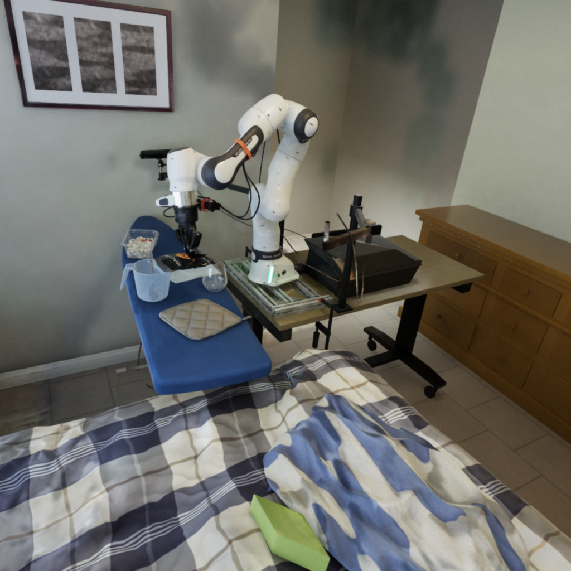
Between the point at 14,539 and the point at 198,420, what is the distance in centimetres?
48.4

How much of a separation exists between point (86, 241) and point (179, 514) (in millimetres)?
1613

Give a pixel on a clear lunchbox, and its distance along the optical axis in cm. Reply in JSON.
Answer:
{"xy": [130, 234], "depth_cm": 189.8}

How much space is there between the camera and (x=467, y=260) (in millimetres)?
2716

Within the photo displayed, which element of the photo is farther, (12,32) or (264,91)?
(264,91)

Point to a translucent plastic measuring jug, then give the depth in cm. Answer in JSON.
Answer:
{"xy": [153, 288], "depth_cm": 147.3}

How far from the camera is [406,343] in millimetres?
2601

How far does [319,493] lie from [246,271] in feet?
3.779

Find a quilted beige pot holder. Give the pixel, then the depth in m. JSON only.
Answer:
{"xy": [218, 319], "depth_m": 1.450}

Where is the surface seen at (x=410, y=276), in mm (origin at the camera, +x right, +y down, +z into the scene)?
(580, -40, 1997)

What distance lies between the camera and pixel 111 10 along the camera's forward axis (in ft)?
6.021

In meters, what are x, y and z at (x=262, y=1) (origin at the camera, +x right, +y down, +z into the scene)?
(-0.113, -1.388, 2.105)

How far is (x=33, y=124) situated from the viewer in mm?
1892

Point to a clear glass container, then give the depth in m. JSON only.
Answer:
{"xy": [215, 277], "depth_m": 1.587}

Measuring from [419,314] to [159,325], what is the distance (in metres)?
1.629

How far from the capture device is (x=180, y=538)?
957mm

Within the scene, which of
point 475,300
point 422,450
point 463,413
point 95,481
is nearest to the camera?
point 95,481

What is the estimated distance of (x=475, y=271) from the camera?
7.359ft

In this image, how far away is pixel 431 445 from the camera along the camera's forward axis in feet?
4.085

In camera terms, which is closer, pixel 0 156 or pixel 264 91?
pixel 0 156

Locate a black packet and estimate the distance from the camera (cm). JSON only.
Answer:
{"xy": [186, 264], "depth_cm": 140.4}

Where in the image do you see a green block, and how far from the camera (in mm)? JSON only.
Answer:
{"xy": [281, 529], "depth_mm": 902}

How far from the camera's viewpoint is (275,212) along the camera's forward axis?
1.610 meters
